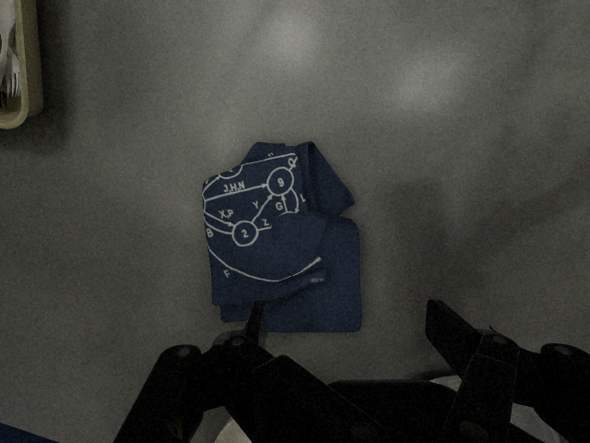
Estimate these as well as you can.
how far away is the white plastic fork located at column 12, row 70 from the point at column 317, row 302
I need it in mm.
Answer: 452 millimeters
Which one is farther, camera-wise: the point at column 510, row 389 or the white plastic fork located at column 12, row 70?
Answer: the white plastic fork located at column 12, row 70
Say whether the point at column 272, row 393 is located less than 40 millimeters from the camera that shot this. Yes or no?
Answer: no
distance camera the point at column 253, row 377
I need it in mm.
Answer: 90 millimeters
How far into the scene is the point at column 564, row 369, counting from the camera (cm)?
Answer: 9.7 centimeters
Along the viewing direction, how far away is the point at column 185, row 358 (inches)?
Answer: 3.9 inches
